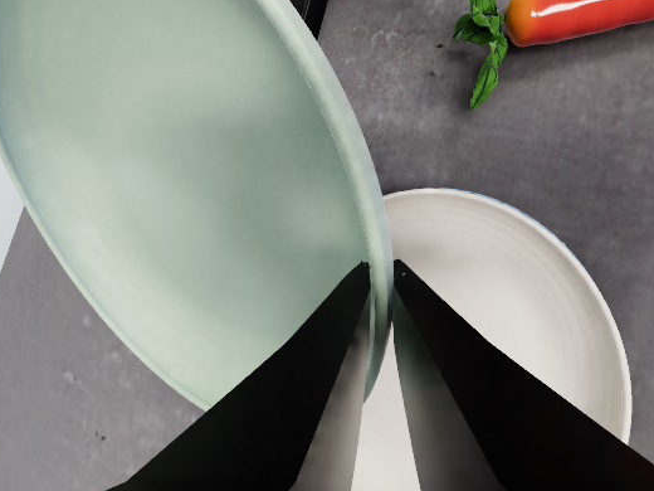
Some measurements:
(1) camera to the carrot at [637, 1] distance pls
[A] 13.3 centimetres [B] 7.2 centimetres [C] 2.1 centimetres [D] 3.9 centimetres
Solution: A
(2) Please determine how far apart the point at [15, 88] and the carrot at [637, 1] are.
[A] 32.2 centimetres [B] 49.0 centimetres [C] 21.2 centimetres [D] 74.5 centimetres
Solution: A
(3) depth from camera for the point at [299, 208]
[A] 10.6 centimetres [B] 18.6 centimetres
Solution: A
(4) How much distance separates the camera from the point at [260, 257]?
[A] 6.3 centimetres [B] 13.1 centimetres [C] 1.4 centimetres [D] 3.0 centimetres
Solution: B
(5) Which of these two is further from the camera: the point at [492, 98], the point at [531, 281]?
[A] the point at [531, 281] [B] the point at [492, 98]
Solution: B
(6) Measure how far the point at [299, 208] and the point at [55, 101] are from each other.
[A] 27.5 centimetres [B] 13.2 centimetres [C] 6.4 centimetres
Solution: B
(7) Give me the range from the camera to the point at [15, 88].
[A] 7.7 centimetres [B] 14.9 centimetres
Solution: B
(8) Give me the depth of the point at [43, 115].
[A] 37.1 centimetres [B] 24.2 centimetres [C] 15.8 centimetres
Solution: C
